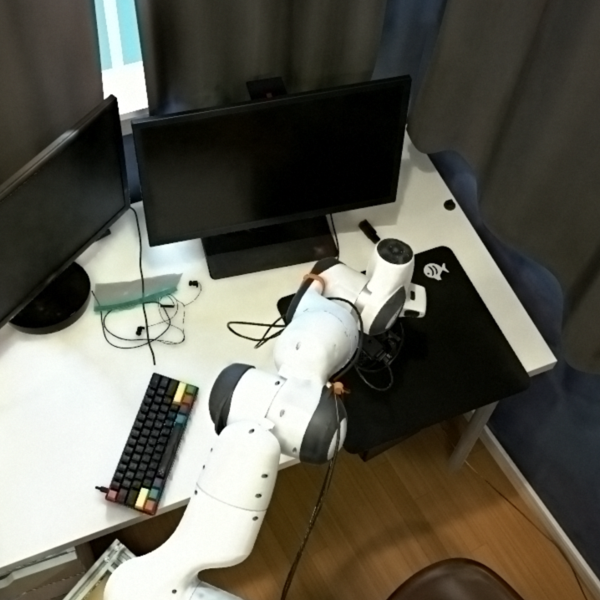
[request] What's the distance to the black mechanical keyboard @ x=132, y=482 from the camera position (m)? Format: JSON
[reply] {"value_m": 1.82}
[request] What's the distance to the translucent teal-edged sheet @ x=127, y=292 from the camera position (m)? Format: JSON
[reply] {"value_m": 2.08}
[request] What's the distance to the black monitor @ x=43, y=285 from the camera position (m)? Format: JSON
[reply] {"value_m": 1.95}
[request] What's the distance to the spot at pixel x=443, y=523 from the camera position (m)? Format: JSON
[reply] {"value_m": 2.62}
[request] What's the distance to the spot at pixel x=507, y=194 from the camera position (m)? Format: JSON
[reply] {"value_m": 1.96}
[request] What's the distance to the spot at pixel x=277, y=330 from the camera position (m)? Format: JSON
[reply] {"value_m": 2.06}
